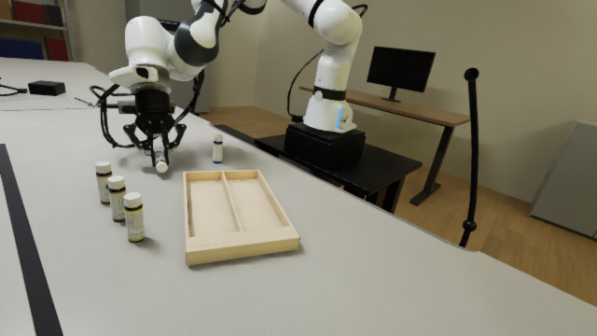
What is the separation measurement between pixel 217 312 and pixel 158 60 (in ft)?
1.90

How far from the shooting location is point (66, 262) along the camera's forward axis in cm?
37.8

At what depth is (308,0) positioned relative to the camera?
854 mm

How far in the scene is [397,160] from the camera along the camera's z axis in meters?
1.18

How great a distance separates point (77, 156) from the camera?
0.68 m

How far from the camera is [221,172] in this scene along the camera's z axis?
652mm

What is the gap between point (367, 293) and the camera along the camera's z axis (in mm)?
402

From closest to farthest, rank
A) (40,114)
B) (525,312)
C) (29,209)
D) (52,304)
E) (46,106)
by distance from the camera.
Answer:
(52,304)
(525,312)
(29,209)
(40,114)
(46,106)

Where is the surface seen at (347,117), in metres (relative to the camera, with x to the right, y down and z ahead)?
(0.182, -0.189, 1.025)

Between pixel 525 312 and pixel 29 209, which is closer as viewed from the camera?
pixel 525 312

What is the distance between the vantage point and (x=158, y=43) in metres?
0.65

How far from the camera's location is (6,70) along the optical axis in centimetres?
153.3

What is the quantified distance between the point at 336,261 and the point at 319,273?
44 millimetres

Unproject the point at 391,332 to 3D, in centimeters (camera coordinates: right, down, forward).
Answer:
(11.7, 20.8, 34.8)

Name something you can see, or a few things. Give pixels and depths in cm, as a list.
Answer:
- black box (48,89): 115.3 cm
- light wooden box (248,215): 54.0 cm
- white bottle (138,234): 42.6 cm

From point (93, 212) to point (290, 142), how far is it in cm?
66.9

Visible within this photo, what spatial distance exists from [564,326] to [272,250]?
0.44m

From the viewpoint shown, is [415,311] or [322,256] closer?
[415,311]
